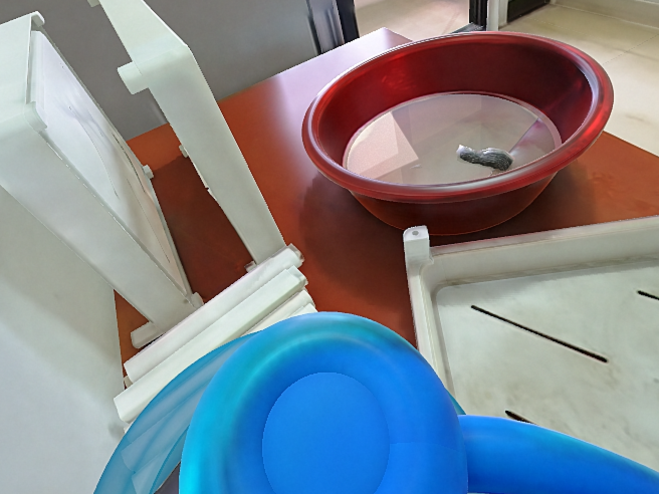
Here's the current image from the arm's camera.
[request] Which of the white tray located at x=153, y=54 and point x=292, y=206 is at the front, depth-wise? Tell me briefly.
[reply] The closer one is the white tray located at x=153, y=54.
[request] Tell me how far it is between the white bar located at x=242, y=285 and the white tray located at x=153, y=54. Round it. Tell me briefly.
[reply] Best guess: 10 inches.
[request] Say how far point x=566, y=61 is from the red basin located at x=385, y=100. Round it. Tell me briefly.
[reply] Just about 10 inches.
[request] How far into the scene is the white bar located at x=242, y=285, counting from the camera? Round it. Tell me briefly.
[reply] Maybe 19 inches.
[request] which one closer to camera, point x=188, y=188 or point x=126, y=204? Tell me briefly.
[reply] Point x=126, y=204 is closest.
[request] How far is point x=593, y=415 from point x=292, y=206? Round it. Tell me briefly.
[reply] It's about 17 inches.
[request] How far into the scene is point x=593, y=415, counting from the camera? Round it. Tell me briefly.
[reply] 13 inches, roughly.
